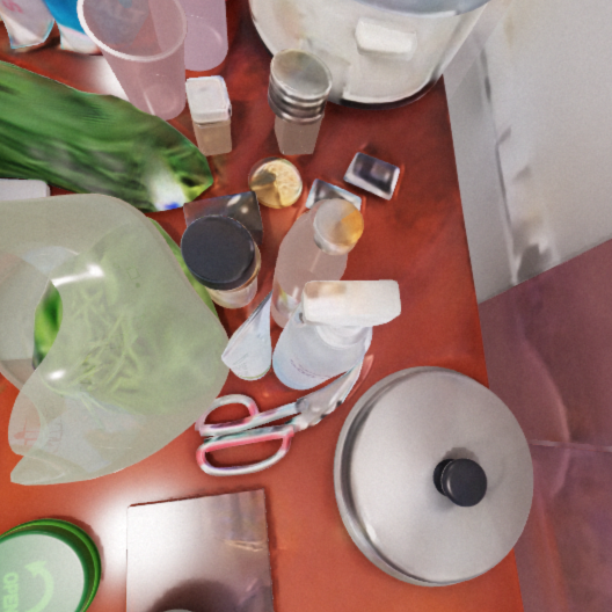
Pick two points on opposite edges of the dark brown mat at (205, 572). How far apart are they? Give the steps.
Physical span ≈ 13.7 cm
Edges: (126, 579), (269, 568)
Span in the image = √((269 − 126)² + (579 − 568)²) = 143 px
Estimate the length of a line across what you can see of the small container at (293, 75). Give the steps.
Physical span ≈ 6.2 cm
Edges: (267, 99), (325, 105)
Span in the image = √((325 − 267)² + (105 − 99)²) = 58 px
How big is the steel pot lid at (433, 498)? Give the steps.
Physical span ≈ 24.0 cm
Edges: (433, 366), (433, 586)
Span in the image = 586 − 366 = 220 px
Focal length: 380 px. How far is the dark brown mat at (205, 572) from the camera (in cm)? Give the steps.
Distance = focal length × physical span ÷ span in the image = 380 × 13.7 ÷ 143 = 36.4 cm
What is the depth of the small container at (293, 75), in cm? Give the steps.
Distance = focal length × physical span ÷ span in the image = 380 × 6.2 ÷ 58 = 40.6 cm
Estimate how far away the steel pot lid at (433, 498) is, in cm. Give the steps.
Distance = focal length × physical span ÷ span in the image = 380 × 24.0 ÷ 220 = 41.5 cm
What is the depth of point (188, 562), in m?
0.380
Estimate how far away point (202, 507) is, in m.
0.391
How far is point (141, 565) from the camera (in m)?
0.372
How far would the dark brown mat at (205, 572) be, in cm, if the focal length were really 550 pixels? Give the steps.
Distance = focal length × physical span ÷ span in the image = 550 × 13.7 ÷ 143 = 52.7 cm
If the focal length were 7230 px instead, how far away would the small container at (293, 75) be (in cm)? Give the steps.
Distance = focal length × physical span ÷ span in the image = 7230 × 6.2 ÷ 58 = 772.9 cm
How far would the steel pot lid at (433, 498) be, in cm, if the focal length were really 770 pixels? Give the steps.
Distance = focal length × physical span ÷ span in the image = 770 × 24.0 ÷ 220 = 84.0 cm
